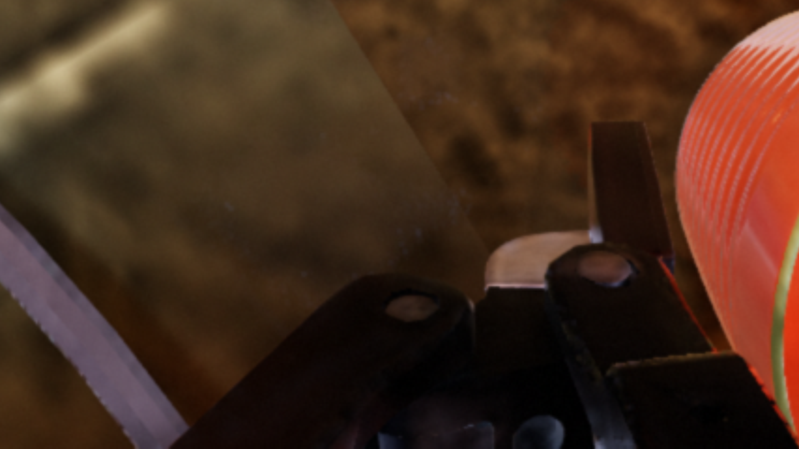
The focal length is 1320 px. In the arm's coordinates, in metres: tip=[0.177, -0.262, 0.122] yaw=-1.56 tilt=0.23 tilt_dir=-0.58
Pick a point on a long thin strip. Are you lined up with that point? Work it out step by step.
Long thin strip: at (109, 354)
Where the gripper would land: (714, 150)
Error right in the image: about -0.088 m
Error up in the image: about -0.026 m
Image right, in the arm's axes = (cos(yaw), sin(yaw)) = (cos(-1.56), sin(-1.56)) = (0.011, -1.000)
Image up, in the arm's axes = (-sin(yaw), cos(yaw)) = (1.000, 0.011)
Move = error right * image right + error up * image up = -0.088 * (0.011, -1.000) + (-0.026) * (1.000, 0.011) = (-0.027, 0.088) m
New position = tip + move = (0.177, -0.262) + (-0.027, 0.088) = (0.150, -0.174) m
Length of the move = sqrt((-0.027)^2 + 0.088^2) = 0.092 m
Lined up (within 0.02 m)? 0.092 >= 0.02, so no
